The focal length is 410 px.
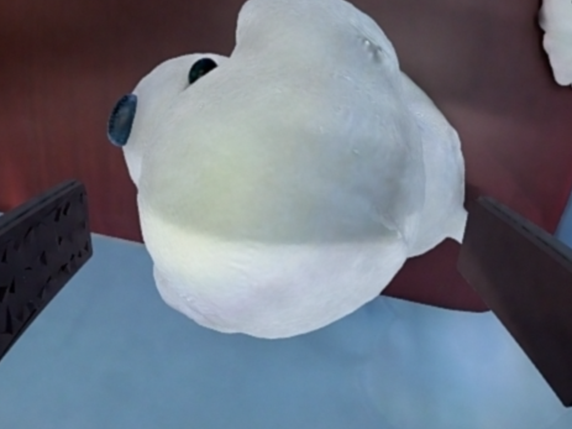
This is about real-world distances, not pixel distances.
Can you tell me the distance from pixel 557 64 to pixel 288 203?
22.7cm

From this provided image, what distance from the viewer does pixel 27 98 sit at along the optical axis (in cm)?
30.7

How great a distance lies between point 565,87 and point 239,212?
0.260 metres

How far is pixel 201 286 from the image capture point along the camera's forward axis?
0.328 feet

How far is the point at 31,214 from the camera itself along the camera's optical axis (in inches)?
2.71

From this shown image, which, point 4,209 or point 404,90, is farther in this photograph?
point 4,209

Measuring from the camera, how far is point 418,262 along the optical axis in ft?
1.010

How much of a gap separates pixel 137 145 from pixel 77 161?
0.233 m

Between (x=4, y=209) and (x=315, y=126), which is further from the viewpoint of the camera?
(x=4, y=209)

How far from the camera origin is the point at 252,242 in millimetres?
91

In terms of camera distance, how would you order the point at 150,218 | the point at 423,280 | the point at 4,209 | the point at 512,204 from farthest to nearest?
the point at 4,209 > the point at 423,280 > the point at 512,204 > the point at 150,218

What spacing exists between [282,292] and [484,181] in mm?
228

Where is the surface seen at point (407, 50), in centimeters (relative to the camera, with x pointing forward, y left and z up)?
(24.4, -7.7, 10.8)

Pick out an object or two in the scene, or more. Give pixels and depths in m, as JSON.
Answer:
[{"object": "white plush dog", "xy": [293, 161], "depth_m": 0.088}]

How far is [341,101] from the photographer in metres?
0.093

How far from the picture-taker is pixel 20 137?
32.6 cm

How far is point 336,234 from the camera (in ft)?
0.303

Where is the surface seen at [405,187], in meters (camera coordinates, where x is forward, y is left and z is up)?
(0.101, -0.030, 0.007)
